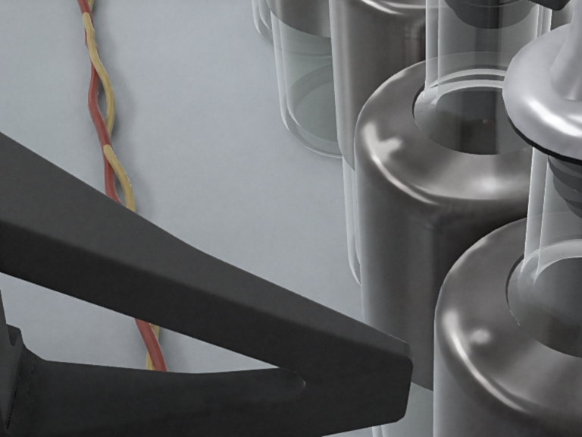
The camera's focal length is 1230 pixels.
Looking through the camera, the point at (44, 94) is about 0.452 metres away.
Of the point at (204, 290) and the point at (484, 424), the lower depth value goes to the point at (204, 290).
From the lens, the point at (319, 160) is about 0.413 metres away.
The distance from the point at (319, 160) to the point at (484, 424) is 0.214 metres.
From where the picture was taken, the point at (377, 400) is about 0.174 metres away.
From the viewpoint of this photo, the point at (523, 61) is 0.182 metres away.
